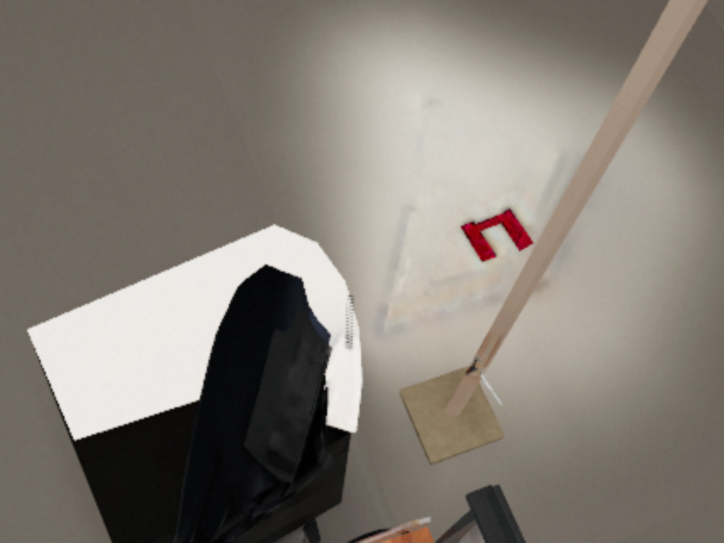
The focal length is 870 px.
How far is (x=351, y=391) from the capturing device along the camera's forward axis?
142.7cm

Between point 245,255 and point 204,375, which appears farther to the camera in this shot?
point 245,255

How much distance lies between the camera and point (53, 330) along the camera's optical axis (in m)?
1.43

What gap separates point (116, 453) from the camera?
1.35m

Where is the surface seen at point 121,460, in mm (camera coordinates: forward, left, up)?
(1343, 372, -292)

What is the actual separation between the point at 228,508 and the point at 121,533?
0.539 feet

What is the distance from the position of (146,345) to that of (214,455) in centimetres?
23.4

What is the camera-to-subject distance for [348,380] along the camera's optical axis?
4.707 ft

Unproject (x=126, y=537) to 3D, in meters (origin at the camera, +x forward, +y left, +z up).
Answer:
(1.289, 0.350, -0.394)

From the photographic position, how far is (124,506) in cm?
131.0

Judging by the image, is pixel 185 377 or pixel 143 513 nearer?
pixel 143 513

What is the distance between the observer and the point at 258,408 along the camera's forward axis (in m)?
1.36

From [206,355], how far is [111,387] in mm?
158

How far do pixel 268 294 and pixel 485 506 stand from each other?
2.132 feet

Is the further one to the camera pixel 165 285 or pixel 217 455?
pixel 165 285

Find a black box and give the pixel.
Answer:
(105, 350)

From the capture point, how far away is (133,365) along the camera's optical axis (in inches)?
55.73

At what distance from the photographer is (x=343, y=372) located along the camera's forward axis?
1441mm
